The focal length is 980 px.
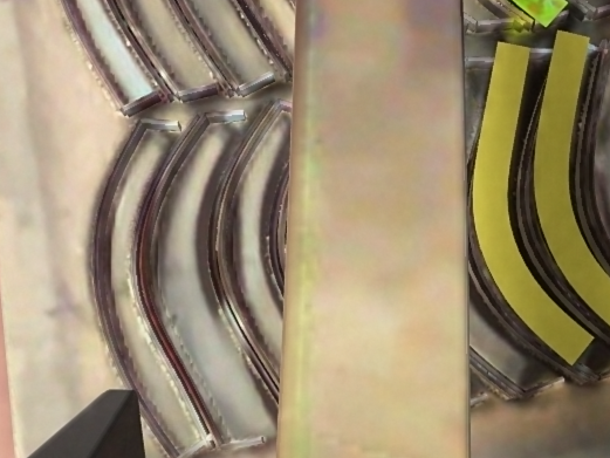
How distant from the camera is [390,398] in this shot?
0.421 feet

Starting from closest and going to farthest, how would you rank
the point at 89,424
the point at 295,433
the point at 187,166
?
the point at 89,424
the point at 295,433
the point at 187,166

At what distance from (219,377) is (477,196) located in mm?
80

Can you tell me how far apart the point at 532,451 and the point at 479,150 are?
76 millimetres

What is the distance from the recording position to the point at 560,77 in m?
0.258

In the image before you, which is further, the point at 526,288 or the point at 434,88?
the point at 526,288

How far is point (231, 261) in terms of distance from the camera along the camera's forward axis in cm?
25.9

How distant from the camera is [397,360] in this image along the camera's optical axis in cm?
12.9

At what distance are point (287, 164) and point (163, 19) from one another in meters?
0.056

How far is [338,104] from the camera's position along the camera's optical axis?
13.8 cm

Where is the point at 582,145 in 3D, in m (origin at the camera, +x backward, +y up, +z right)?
(-0.255, 0.022, 0.073)

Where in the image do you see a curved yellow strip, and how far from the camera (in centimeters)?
(564, 221), 24.9 centimeters

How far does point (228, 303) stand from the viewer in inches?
10.09

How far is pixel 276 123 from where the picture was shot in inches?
10.50

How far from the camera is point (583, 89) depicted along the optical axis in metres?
0.264

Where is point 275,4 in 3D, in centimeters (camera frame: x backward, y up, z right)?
(-27.5, 6.4, -0.8)

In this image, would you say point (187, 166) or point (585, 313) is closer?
point (585, 313)
